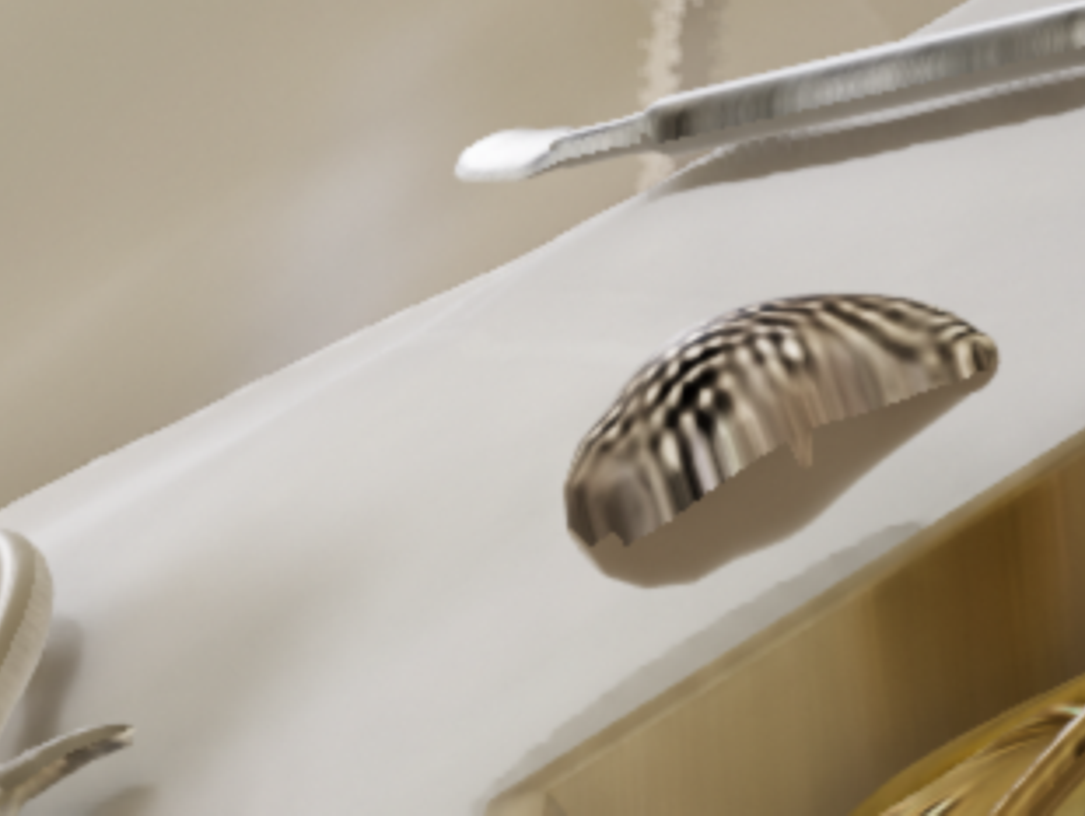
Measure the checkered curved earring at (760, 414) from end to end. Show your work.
True size ~ 2.7 cm
Edges: (584, 553), (909, 298)
Size in pixels = sqrt((909 - 584)**2 + (553 - 298)**2) = 413 px
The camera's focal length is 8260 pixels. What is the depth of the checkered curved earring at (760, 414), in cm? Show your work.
Distance from the camera = focal length * true size / size in pixels = 8260 * 2.7 / 413 = 54.0 cm
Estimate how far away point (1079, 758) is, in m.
0.410
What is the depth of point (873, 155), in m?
0.646
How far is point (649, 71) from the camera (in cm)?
88.4
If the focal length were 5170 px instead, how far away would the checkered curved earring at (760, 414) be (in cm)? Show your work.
Distance from the camera = focal length * true size / size in pixels = 5170 * 2.7 / 413 = 33.8 cm
